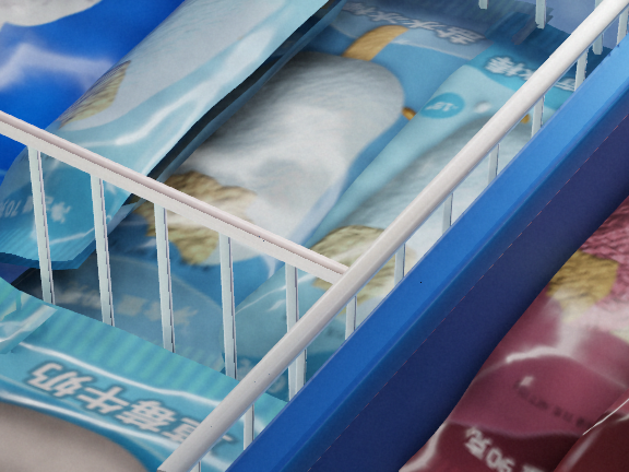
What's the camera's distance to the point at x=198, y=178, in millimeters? 971
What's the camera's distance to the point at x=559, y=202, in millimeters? 904
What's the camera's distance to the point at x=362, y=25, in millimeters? 1021
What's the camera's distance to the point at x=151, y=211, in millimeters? 964
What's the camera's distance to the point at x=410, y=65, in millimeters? 1007
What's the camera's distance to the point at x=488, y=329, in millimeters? 896
